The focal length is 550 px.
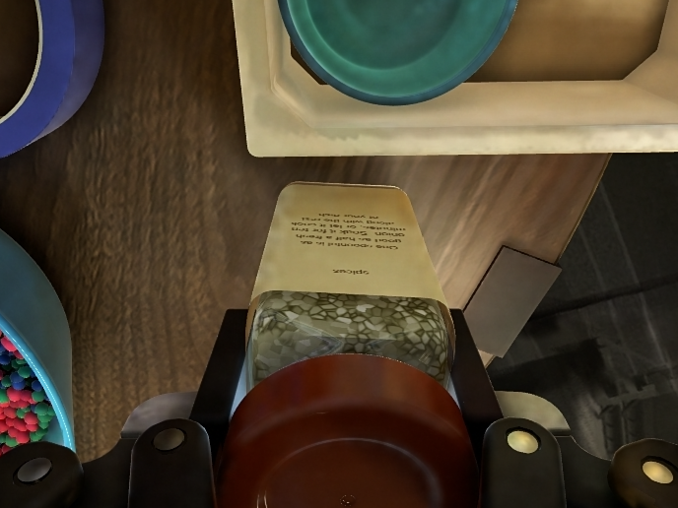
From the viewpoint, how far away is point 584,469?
87mm

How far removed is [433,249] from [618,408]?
1722mm

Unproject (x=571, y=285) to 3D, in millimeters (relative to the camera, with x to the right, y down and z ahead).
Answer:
(616, 85, 1446)

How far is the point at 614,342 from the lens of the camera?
1536 millimetres

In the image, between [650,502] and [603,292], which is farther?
[603,292]

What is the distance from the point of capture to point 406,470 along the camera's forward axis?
88 millimetres

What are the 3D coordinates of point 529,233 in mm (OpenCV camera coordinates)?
(74, -8, 212)

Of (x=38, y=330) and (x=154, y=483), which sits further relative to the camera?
(x=38, y=330)

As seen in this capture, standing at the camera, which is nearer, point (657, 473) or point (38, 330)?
point (657, 473)

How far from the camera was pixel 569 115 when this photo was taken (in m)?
0.140

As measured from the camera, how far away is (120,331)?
236 millimetres

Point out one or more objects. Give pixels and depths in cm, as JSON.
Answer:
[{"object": "blue tape roll", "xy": [58, 24], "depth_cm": 15.8}, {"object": "blue bowl", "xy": [12, 300], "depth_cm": 16.8}]

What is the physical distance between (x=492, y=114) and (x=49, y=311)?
0.539 ft

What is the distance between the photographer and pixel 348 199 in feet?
0.525

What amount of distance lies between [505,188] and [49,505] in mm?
174

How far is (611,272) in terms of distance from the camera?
1.426 metres

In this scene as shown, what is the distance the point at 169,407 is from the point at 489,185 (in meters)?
0.146

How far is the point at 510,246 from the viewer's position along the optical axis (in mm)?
215
